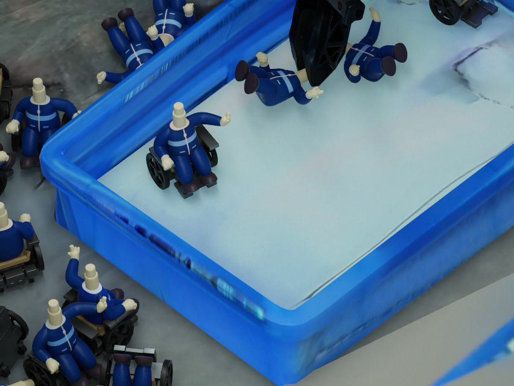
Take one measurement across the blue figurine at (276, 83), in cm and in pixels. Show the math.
Physical size ~ 5.5 cm
Endpoints: (235, 68), (313, 97)
Size in the image = sqrt((313 - 235)**2 + (97 - 68)**2) = 83 px
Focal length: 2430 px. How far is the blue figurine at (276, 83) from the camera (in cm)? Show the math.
Depth = focal length * physical size / size in the image = 2430 * 5.5 / 83 = 161.0 cm
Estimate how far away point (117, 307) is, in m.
1.483
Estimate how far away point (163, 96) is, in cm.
161.3
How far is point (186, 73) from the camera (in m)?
1.620
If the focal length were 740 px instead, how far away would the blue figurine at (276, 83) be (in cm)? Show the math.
Depth = focal length * physical size / size in the image = 740 * 5.5 / 83 = 49.0 cm
